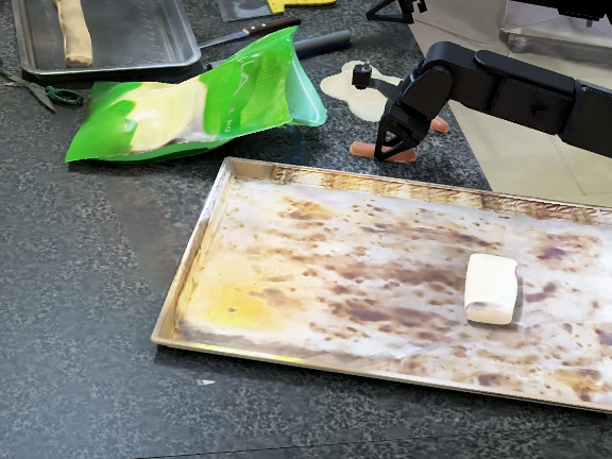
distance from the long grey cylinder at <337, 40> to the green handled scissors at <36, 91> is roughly 0.53 m
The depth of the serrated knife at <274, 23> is 2.47 m.
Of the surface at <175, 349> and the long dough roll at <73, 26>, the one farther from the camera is the long dough roll at <73, 26>.
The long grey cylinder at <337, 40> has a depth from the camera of 2.42 m.
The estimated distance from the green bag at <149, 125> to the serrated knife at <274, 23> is 0.48 m.
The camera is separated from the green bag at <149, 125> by 2.07 m.
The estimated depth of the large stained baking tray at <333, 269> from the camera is 1.89 m.
